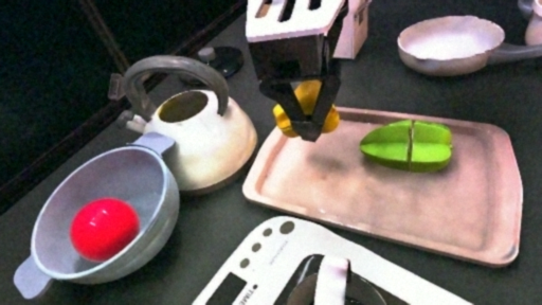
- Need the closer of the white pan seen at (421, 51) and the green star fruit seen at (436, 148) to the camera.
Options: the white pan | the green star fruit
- the green star fruit
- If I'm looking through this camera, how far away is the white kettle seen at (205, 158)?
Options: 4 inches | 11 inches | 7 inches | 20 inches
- 11 inches
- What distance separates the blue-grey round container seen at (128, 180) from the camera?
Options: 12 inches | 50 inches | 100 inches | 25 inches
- 12 inches
